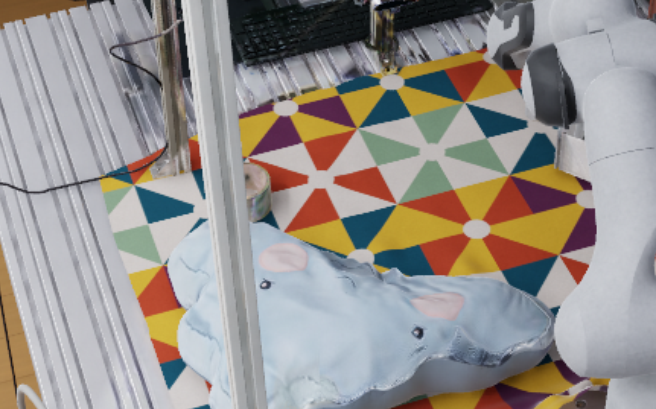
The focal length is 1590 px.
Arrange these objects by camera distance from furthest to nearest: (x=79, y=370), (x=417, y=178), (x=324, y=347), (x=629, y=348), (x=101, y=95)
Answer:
(x=101, y=95)
(x=417, y=178)
(x=79, y=370)
(x=324, y=347)
(x=629, y=348)

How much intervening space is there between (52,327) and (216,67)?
118.5 centimetres

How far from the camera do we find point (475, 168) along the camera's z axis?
2548 millimetres

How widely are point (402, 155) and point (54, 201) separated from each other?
0.564 m

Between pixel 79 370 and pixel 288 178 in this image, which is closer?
pixel 79 370

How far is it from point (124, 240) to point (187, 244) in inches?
6.41

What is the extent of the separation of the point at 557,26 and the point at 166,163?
77.6cm

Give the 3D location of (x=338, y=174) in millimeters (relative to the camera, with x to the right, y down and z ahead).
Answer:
(17, -49, 2549)

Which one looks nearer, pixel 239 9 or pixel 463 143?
pixel 463 143

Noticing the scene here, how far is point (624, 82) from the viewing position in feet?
5.980

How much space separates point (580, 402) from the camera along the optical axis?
2185mm

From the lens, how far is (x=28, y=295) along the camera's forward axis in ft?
7.879

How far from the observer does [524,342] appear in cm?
216.1

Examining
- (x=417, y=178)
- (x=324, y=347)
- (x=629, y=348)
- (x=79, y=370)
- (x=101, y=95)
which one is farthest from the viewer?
(x=101, y=95)

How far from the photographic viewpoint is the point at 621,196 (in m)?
1.800

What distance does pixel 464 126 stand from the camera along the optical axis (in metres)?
2.621

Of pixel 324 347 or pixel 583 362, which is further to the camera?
pixel 324 347

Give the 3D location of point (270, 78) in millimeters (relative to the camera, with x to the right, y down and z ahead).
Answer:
(-100, -217, 2735)

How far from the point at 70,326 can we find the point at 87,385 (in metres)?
0.120

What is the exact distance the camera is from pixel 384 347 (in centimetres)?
213.6

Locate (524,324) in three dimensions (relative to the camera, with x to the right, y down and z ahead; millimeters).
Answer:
(271, 166, 2192)

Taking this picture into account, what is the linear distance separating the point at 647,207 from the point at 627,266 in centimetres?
7.2

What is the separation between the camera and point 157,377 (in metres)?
2.260
